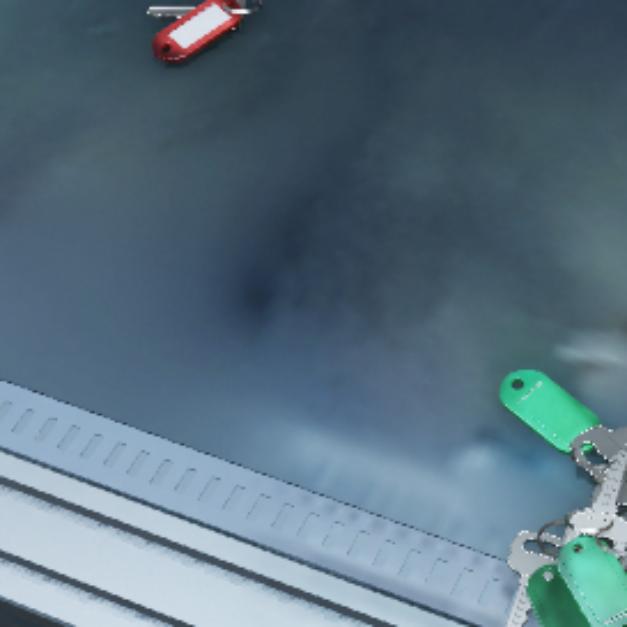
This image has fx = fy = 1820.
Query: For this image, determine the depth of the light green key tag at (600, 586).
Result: 67.6 centimeters.
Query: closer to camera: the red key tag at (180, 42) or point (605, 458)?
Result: Point (605, 458).
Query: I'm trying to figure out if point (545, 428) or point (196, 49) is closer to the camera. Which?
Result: Point (545, 428).
